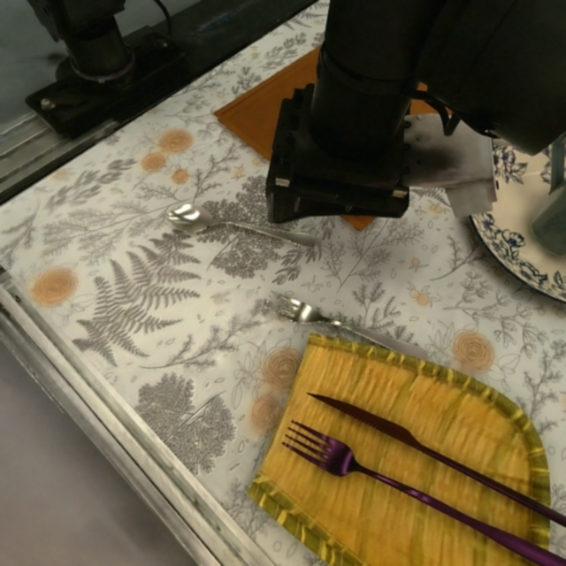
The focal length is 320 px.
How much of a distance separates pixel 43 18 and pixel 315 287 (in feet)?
1.272

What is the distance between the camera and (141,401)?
0.918 ft

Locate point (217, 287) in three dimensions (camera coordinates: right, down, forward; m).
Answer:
(-0.066, 0.005, 0.325)

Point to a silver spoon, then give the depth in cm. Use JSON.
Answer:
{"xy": [195, 223], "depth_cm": 35.0}

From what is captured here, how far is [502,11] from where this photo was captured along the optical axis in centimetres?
11.0

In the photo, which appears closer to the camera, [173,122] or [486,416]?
[486,416]

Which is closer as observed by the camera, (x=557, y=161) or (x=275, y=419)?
(x=275, y=419)

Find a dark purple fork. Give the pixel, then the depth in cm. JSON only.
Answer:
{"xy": [342, 460], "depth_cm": 25.2}

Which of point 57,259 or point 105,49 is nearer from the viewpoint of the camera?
point 57,259

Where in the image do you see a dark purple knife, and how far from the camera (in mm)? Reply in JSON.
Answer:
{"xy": [362, 416], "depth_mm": 262}

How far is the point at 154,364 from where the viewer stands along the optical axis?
29.3 cm

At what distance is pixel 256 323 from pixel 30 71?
0.473 m

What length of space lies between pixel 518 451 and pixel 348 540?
0.153 meters

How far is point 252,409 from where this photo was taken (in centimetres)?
28.2

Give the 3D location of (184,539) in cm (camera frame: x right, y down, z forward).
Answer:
(-8.4, 21.8, 27.6)

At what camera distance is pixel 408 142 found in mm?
218

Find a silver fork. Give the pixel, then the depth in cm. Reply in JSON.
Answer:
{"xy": [306, 312], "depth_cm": 31.6}

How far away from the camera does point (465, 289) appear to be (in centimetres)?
33.6

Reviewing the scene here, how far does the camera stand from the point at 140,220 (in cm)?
35.1

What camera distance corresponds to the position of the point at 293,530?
214mm

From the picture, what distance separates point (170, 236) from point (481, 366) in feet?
1.101
